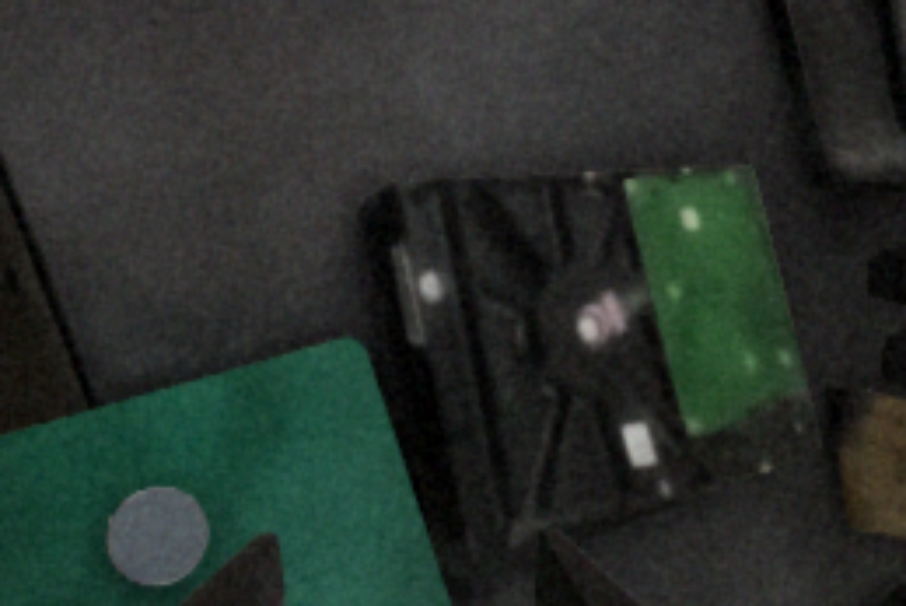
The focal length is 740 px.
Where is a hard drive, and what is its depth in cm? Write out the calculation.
Pixel: (505, 320)
Opposite edges: (554, 175), (633, 521)
Apparent size = sqrt((633 - 554)^2 + (521 - 175)^2) = 355 px
Actual size ≈ 10.0 cm
Depth = focal length * actual size / apparent size = 740 * 10.0 / 355 = 20.8 cm
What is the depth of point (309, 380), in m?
0.176
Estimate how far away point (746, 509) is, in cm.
25.9
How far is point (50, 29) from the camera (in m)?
0.169
